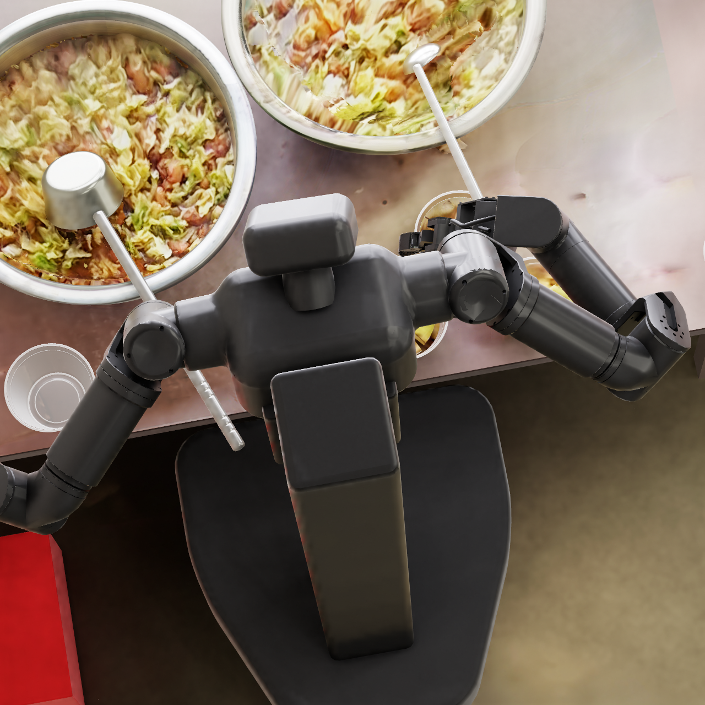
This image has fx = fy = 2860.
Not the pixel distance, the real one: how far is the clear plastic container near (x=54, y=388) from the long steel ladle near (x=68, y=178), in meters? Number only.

0.35

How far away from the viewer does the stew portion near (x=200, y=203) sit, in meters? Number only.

4.64

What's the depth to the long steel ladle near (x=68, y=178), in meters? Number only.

4.56

